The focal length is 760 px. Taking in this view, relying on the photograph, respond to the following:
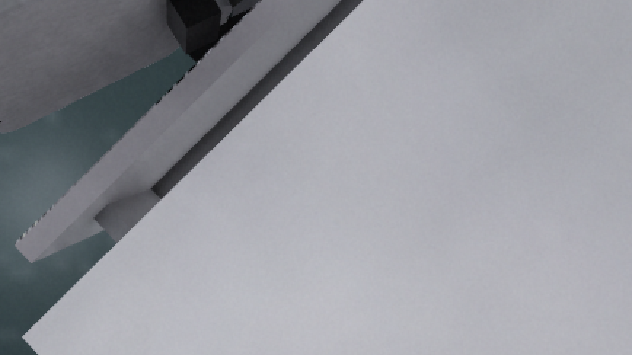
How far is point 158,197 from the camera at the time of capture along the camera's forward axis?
560 mm

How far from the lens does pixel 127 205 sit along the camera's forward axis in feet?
1.638

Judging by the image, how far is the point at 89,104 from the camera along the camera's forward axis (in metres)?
1.176

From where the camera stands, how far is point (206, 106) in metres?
0.464

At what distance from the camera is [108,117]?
46.28 inches

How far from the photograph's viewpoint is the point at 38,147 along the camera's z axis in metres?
1.189

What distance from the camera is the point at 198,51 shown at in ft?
2.907

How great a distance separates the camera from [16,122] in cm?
47.1

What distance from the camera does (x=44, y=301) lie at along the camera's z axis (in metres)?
1.211
